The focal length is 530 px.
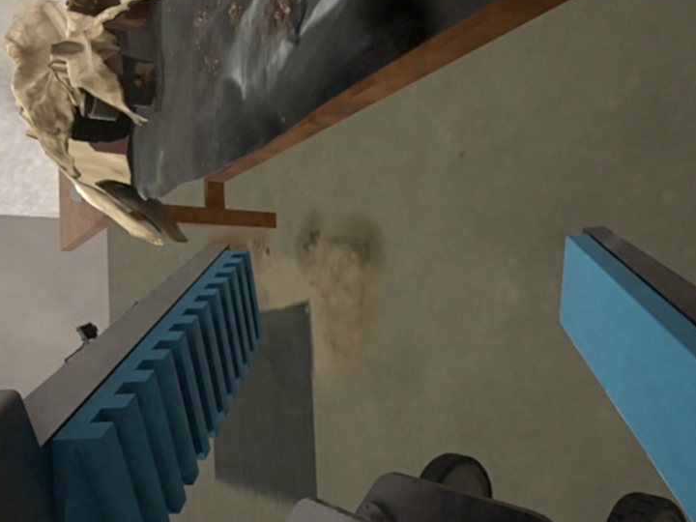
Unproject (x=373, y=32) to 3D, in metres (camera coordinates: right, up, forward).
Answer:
(0.018, 0.148, 0.349)

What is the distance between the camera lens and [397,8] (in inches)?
12.92

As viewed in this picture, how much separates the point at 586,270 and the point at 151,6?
2.769 feet

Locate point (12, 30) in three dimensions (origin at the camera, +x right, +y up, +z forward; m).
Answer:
(-0.471, 0.324, 0.805)

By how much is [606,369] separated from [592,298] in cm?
1.0

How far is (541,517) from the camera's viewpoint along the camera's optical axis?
56.3 centimetres

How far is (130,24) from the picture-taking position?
79.8 centimetres

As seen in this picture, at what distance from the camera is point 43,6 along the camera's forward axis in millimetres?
825

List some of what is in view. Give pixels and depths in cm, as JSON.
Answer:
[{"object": "crumpled beige cloth", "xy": [60, 51], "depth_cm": 72.8}]

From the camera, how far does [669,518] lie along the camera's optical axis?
0.633 meters

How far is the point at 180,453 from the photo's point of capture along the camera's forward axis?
0.057m

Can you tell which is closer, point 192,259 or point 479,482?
point 192,259

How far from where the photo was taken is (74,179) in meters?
0.811

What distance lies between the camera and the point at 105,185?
0.855 meters

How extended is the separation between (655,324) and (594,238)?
2.7cm

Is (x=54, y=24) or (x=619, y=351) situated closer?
(x=619, y=351)

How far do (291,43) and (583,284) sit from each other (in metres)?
0.414

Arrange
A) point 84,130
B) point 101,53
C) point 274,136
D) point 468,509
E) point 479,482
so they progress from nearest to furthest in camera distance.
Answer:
point 274,136 < point 468,509 < point 101,53 < point 84,130 < point 479,482
